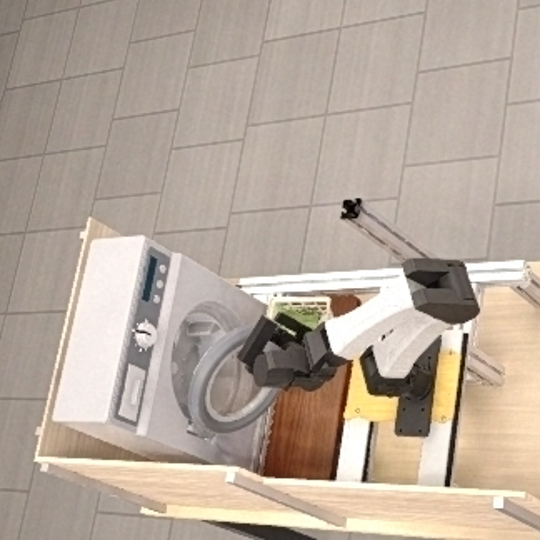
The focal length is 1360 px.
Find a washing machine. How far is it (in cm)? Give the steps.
Location: (134, 274)
Edges: (146, 458), (191, 260)
Span in pixels = sqrt((191 - 146)^2 + (458 - 260)^2) = 203 px
True span: about 40.2 cm
Depth = focal length * true span / span in pixels = 1360 * 40.2 / 203 = 269.3 cm
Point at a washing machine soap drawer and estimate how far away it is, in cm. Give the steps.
Location: (132, 397)
Edges: (127, 418), (137, 366)
Span in pixels = sqrt((137 - 127)^2 + (418 - 366)^2) = 53 px
True span: about 9.8 cm
Depth = focal length * true span / span in pixels = 1360 * 9.8 / 53 = 251.5 cm
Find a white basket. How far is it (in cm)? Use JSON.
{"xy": [272, 302], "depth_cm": 284.7}
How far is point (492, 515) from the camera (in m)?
2.444
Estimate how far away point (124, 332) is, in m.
2.512
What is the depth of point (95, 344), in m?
2.543
